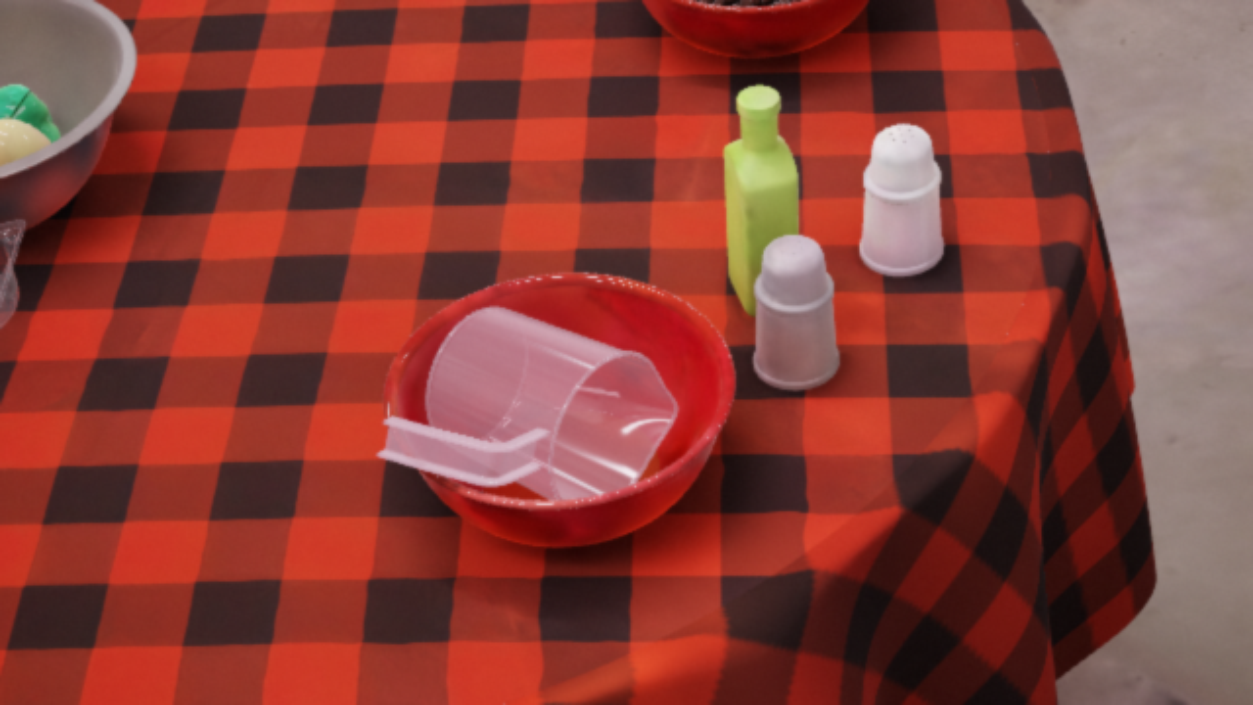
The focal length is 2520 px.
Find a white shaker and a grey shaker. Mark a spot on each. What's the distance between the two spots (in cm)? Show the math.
White shaker: at (903, 169), depth ≈ 125.1 cm
Grey shaker: at (797, 306), depth ≈ 119.6 cm
Difference in the image plane ≈ 8.9 cm
Depth difference = 125.1 − 119.6 = 5.5 cm
Straight-line distance = √(difference in the image plane² + depth difference²) = √(8.9² + 5.5²) = 10.5 cm
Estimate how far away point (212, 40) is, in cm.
150.8
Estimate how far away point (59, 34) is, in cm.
142.3
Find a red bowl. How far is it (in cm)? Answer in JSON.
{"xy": [705, 36], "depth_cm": 141.7}
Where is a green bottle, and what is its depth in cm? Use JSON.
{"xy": [762, 198], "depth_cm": 122.3}
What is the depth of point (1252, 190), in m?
2.53
